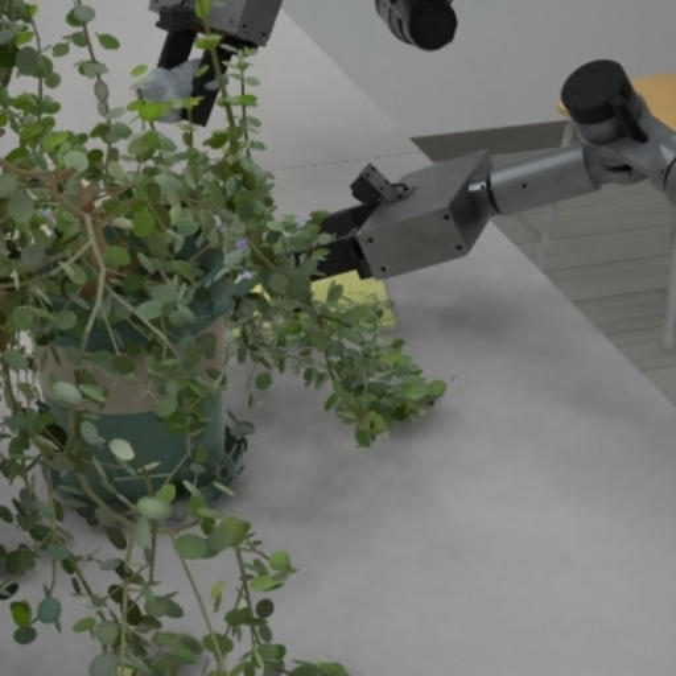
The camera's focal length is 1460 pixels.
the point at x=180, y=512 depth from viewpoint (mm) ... 994
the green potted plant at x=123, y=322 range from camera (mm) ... 933
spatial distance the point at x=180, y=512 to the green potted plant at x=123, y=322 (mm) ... 145
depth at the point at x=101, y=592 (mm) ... 929
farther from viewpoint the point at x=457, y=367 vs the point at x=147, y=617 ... point at x=457, y=367
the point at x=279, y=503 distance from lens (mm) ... 1016
